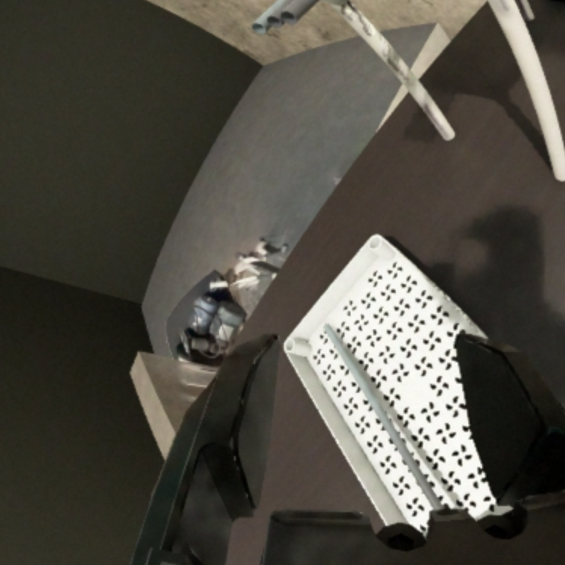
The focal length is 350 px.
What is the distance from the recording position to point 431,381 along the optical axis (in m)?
0.30

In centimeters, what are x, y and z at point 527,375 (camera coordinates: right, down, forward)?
(5.4, 1.8, 6.1)

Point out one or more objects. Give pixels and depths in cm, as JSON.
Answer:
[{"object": "grey rod", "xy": [416, 467], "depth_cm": 25.5}, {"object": "white perforated panel", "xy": [382, 497], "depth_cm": 28.1}]

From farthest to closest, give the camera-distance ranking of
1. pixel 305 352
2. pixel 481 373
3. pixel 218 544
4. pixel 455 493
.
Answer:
pixel 305 352
pixel 455 493
pixel 481 373
pixel 218 544

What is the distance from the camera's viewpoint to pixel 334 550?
23 millimetres

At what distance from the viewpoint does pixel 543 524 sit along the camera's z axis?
0.02 meters

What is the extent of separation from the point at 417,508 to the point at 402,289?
230 mm

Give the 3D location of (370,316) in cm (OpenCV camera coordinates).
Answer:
(10.0, 3.7, 38.4)

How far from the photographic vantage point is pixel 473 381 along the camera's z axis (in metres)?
0.08

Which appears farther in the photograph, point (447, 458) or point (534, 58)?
point (447, 458)

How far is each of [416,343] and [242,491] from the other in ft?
1.00

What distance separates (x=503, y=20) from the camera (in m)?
0.15

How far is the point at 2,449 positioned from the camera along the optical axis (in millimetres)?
1009

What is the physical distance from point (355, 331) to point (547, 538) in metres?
0.38

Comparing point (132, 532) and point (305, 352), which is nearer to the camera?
point (305, 352)

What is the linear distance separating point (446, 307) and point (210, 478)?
12.43 inches

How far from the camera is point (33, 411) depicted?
4.229 ft

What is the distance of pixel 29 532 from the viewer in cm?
78.4
